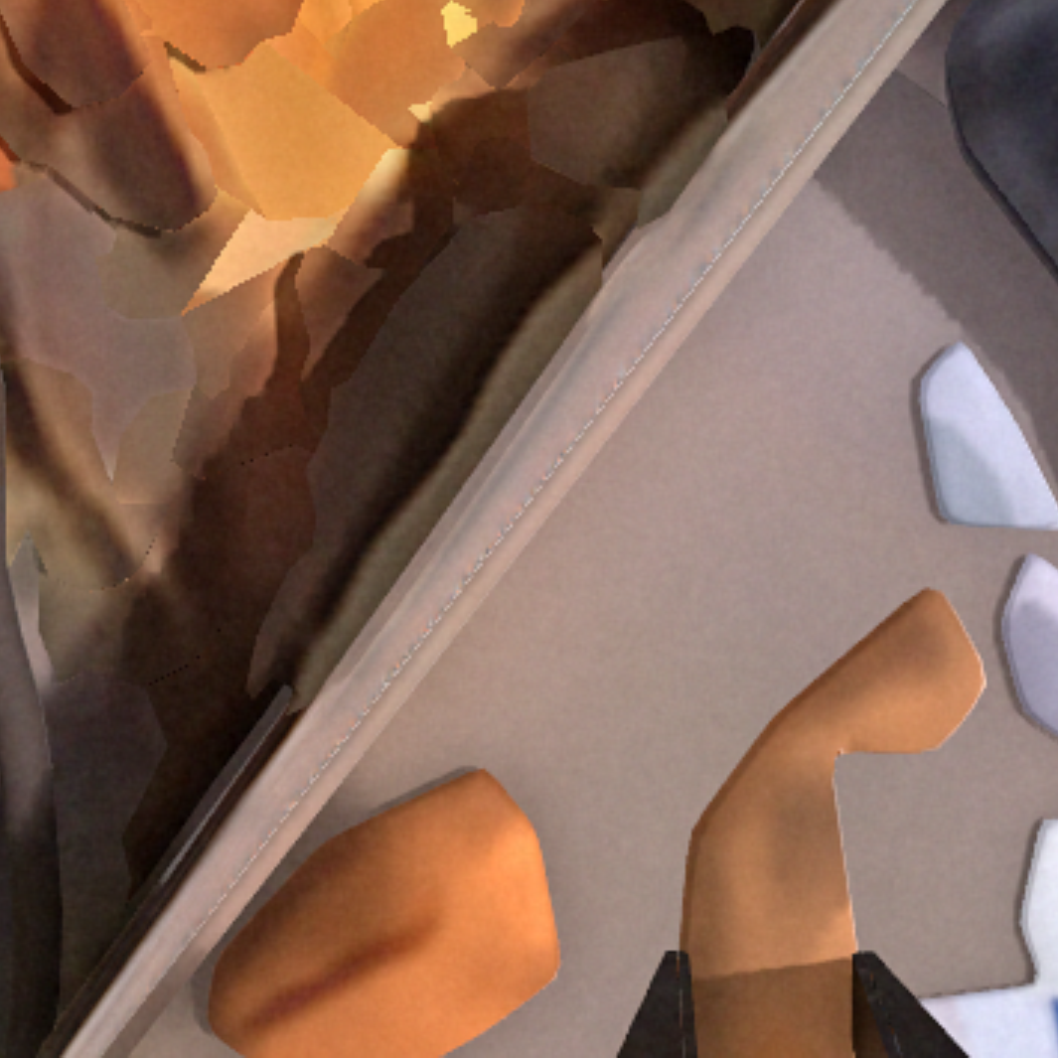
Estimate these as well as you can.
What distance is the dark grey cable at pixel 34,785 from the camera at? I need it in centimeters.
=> 21.7 cm
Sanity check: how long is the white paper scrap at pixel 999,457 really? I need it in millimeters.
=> 26 mm
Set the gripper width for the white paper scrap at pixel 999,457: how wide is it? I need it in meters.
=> 0.014 m
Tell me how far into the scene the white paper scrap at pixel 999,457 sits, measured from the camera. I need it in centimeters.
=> 21.9 cm
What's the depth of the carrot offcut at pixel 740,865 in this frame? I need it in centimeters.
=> 15.3 cm
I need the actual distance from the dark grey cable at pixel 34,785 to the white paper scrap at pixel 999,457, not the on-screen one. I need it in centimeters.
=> 14.6 cm
